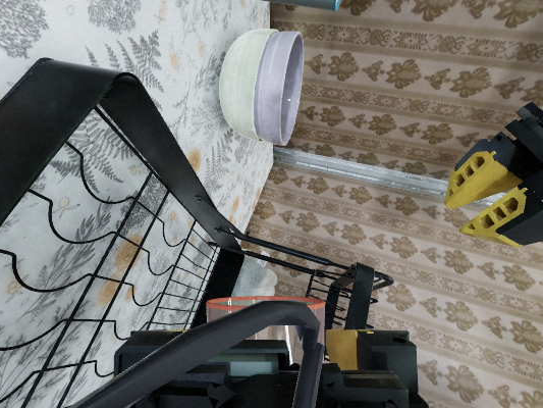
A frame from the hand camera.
The estimated distance from the purple bowl at (271, 122) to the light green bowl at (234, 93) is 61 mm.
Along the camera's viewing axis, the purple bowl at (271, 122) is 350 mm out.
Along the camera's viewing axis, point (239, 212) is 642 mm out.
